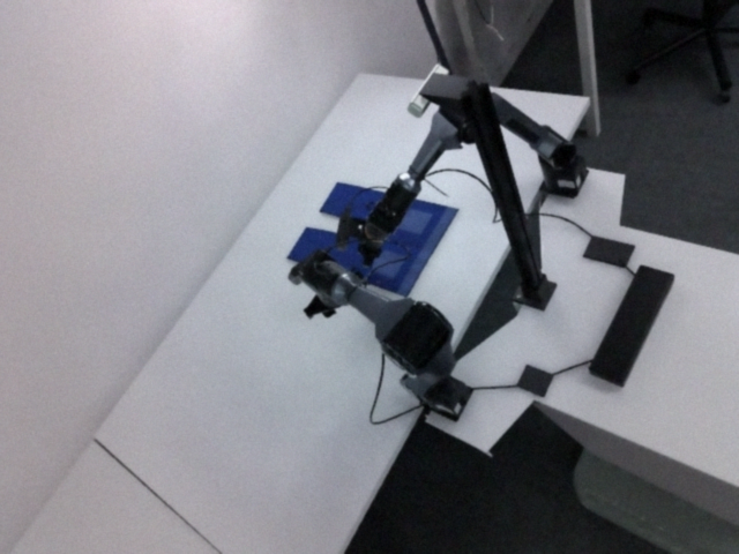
Q1. What's the distance from my viewpoint to the surface at (632, 465) in m?
A1. 1.47 m

Q2. Based on this photo, what's the distance between the surface at (614, 293) and the surface at (450, 82) in m?
A2. 0.63 m

Q3. Need depth of the surface at (471, 191) from the camera. (in m)
A3. 1.46 m

